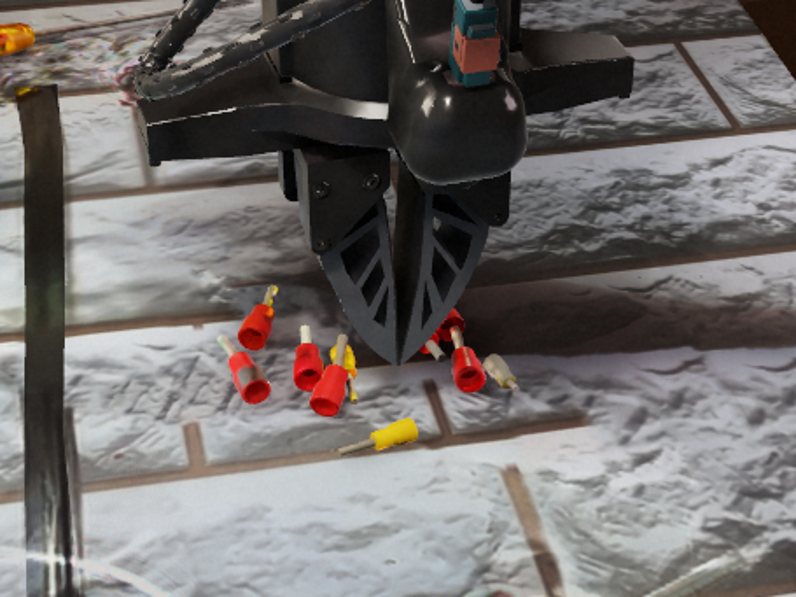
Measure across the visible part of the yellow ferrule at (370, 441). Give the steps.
Actual span ≈ 2.8 cm
Opposite edges: (337, 453), (416, 427)
Apparent span = √((416 - 337)² + (453 - 427)²) = 83 px
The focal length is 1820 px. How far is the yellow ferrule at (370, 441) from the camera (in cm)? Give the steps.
Depth = focal length · actual span / apparent span = 1820 · 2.8 / 83 = 61.4 cm
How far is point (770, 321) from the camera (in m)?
0.670
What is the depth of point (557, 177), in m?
0.751
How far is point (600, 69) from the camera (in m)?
0.554
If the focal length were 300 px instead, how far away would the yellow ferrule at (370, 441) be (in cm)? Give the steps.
Depth = focal length · actual span / apparent span = 300 · 2.8 / 83 = 10.1 cm
